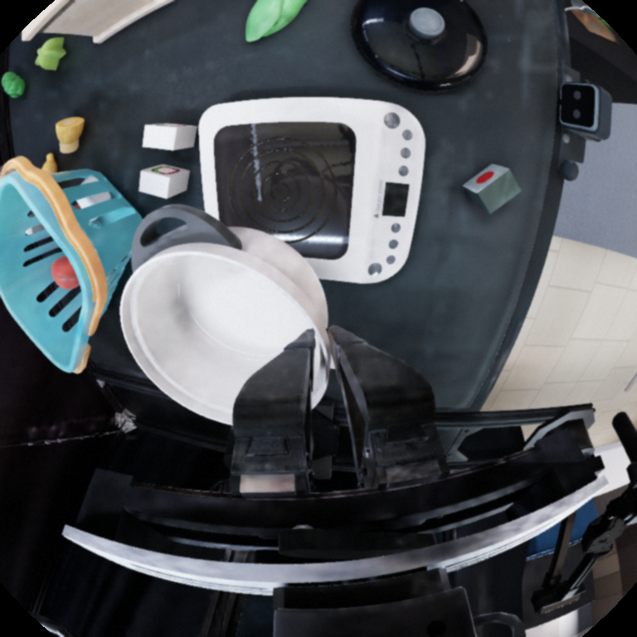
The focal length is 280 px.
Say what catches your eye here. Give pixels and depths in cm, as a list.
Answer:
- small block [499,187]: 17.3 cm
- blue basket [105,251]: 20.1 cm
- white block [164,186]: 21.1 cm

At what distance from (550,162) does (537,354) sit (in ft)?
4.711

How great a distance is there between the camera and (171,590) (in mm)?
300

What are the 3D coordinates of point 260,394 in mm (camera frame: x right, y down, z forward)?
(-17, 22, 80)

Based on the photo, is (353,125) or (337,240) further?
(337,240)

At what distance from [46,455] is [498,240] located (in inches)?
31.52

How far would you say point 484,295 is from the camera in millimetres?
269

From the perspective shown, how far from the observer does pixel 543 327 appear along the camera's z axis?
1097mm

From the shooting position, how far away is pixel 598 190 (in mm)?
673

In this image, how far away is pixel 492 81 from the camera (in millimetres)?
148

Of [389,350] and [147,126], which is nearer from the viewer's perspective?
[147,126]

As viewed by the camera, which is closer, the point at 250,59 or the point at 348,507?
the point at 348,507

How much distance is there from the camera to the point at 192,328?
19.3 cm

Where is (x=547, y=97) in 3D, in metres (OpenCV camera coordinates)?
(0.204, -0.197, 0.138)

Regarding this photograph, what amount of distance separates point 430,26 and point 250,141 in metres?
0.167

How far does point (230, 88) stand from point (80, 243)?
0.591ft

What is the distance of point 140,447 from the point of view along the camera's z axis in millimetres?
535

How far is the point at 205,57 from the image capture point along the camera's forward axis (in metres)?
0.166
